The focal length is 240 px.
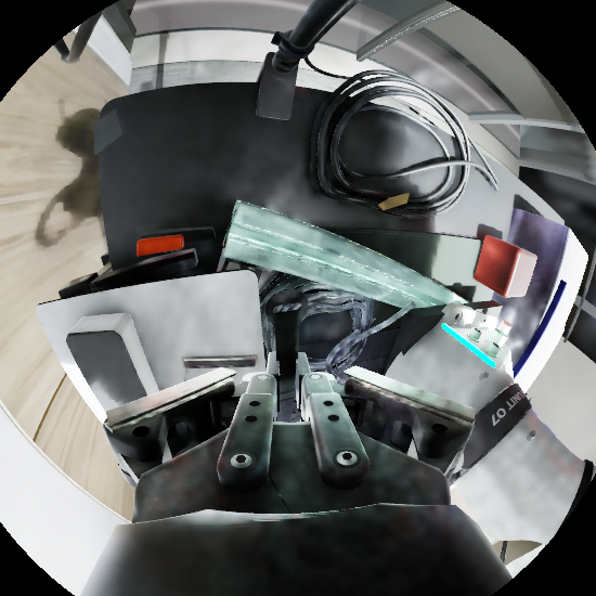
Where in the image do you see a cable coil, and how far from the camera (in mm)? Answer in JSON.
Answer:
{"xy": [319, 147], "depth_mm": 177}

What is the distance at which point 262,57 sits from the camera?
707mm

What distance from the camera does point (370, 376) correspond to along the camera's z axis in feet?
0.31

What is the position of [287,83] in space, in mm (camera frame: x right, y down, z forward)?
(-5, -180, 148)

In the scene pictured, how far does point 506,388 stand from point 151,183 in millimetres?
363

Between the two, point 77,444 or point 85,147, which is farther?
point 85,147

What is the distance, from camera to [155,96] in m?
0.12

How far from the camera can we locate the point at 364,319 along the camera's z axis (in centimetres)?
24.3

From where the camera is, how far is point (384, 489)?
0.139ft

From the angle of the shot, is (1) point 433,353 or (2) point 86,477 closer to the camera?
(1) point 433,353

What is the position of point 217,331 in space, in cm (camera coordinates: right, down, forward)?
(-5.9, 2.4, 16.9)

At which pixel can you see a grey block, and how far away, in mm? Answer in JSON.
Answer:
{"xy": [116, 385], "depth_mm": 135}

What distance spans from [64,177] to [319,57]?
1.17 meters

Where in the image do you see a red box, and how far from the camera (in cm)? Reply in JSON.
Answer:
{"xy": [514, 268], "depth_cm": 23.6}

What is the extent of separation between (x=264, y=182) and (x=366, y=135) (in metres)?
0.11

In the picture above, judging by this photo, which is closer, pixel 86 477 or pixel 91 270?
pixel 86 477

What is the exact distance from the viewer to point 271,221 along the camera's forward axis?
0.15 metres

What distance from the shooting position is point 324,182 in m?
0.19

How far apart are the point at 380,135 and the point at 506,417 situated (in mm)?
282

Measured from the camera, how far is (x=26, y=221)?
0.26 meters
